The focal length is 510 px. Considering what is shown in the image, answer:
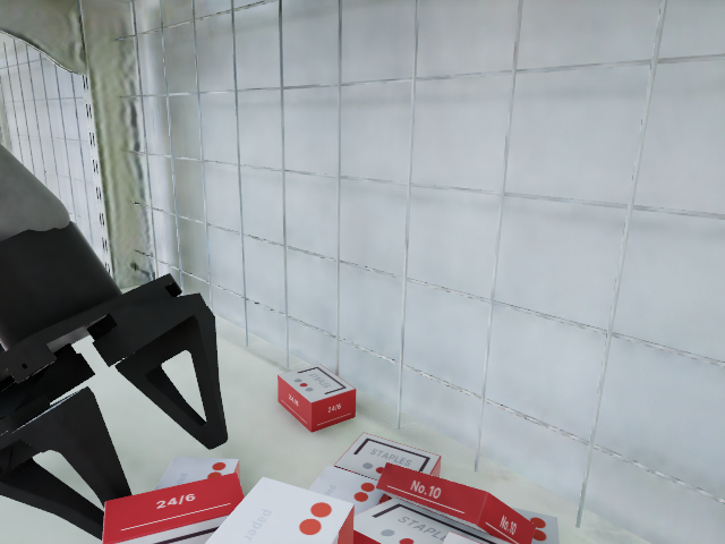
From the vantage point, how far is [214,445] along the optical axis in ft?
1.004

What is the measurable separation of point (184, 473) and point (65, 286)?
0.391ft

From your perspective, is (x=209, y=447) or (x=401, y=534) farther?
(x=209, y=447)

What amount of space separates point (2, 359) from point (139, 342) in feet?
0.180

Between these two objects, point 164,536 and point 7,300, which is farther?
point 7,300

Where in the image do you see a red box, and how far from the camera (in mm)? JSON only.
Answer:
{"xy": [335, 400], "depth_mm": 379}

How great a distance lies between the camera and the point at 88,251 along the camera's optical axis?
0.256 meters

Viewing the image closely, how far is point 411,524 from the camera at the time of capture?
0.729ft

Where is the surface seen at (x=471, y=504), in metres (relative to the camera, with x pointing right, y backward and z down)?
(0.045, -0.213, 0.097)

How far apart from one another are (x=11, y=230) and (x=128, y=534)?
0.141 m

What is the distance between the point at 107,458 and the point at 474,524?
15.4 cm

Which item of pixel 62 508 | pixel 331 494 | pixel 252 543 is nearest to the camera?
pixel 252 543

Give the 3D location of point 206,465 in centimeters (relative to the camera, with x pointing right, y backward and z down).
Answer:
(-8.7, -28.8, 10.8)

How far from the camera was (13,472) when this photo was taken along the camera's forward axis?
22.0 centimetres

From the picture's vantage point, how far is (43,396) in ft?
0.709

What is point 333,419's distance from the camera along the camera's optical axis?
0.382 metres

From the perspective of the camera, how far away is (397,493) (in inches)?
9.76

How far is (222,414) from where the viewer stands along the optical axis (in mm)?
303
